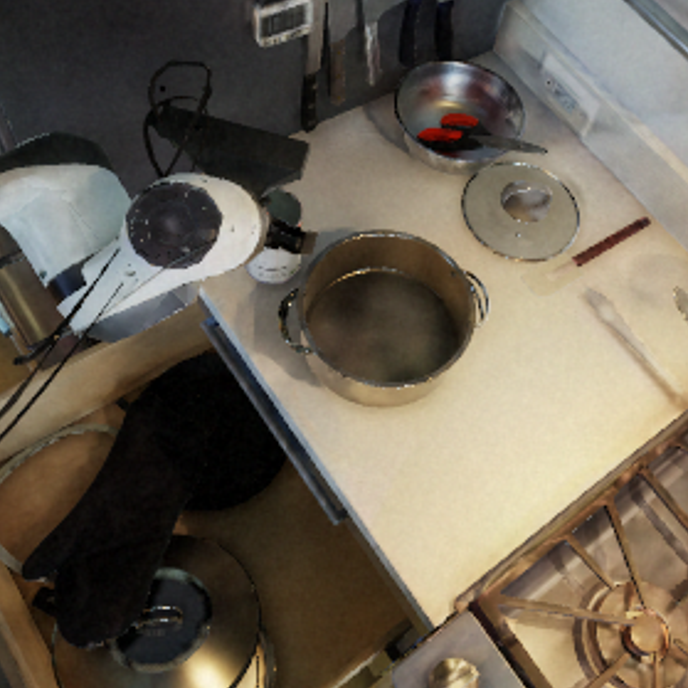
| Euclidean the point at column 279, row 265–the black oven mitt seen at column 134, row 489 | 1.6 ft |
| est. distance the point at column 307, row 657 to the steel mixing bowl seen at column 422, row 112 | 2.8 ft |
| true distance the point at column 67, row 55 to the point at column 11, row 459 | 2.5 ft |
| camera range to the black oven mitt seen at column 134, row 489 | 4.3 ft |
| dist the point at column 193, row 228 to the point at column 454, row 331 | 1.6 ft |
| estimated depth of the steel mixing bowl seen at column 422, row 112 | 4.0 ft |
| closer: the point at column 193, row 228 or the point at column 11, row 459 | the point at column 193, row 228 |
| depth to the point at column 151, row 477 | 4.4 ft |
